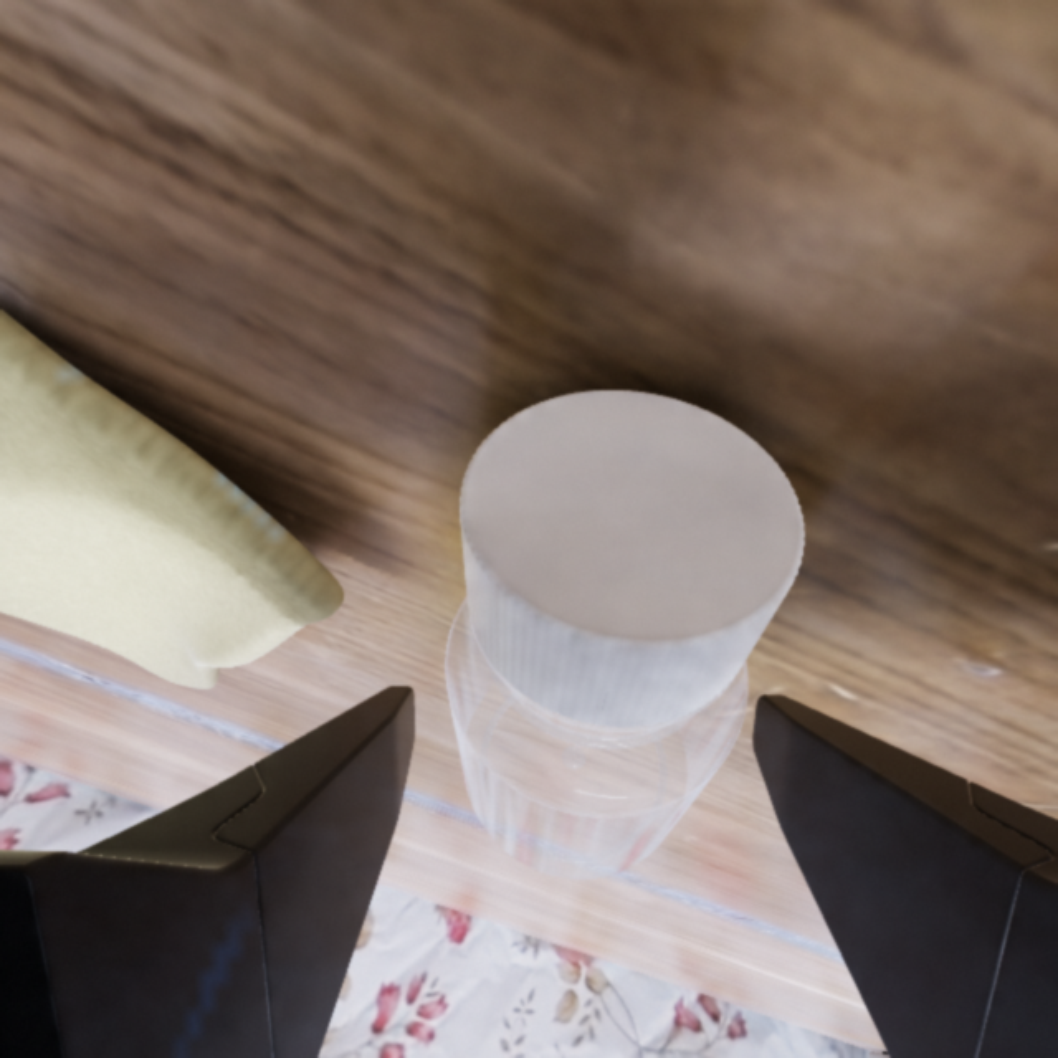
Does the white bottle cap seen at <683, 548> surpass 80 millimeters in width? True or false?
False

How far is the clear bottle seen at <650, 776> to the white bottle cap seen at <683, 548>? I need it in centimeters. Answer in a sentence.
The direct distance between the clear bottle seen at <650, 776> and the white bottle cap seen at <683, 548> works out to 3.4 centimeters.

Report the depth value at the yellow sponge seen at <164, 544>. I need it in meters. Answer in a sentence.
Along the camera's viewing axis, the yellow sponge seen at <164, 544> is 0.126 meters out.

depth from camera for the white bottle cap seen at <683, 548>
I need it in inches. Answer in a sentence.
In camera coordinates, the white bottle cap seen at <683, 548> has a depth of 2.5 inches.

